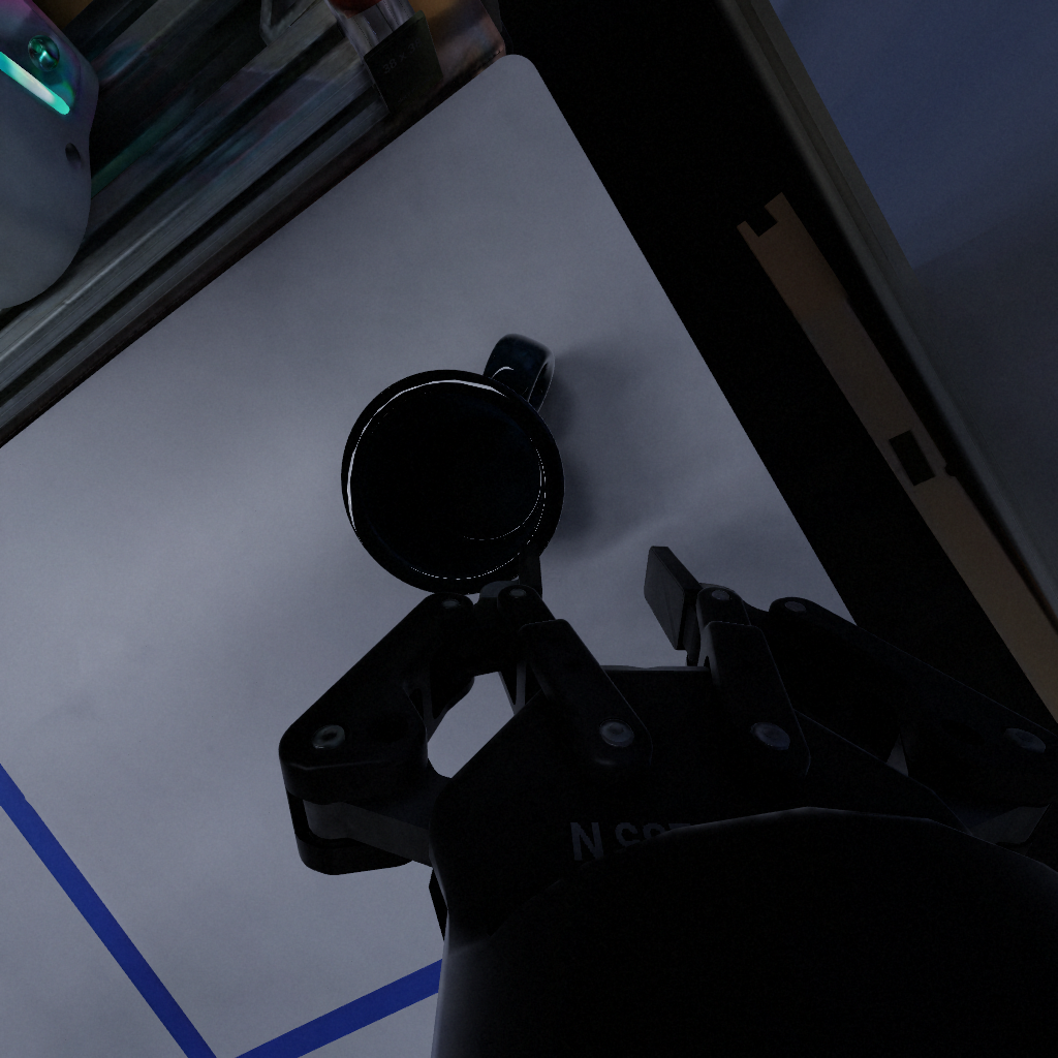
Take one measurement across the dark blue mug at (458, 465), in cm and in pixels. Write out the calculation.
True span ≈ 10.2 cm
Opposite edges: (341, 476), (560, 457)
Span in the image = sqrt((560 - 341)^2 + (476 - 457)^2) = 220 px
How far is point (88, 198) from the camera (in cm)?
24.6
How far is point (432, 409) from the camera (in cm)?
22.6
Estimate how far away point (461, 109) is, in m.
0.267
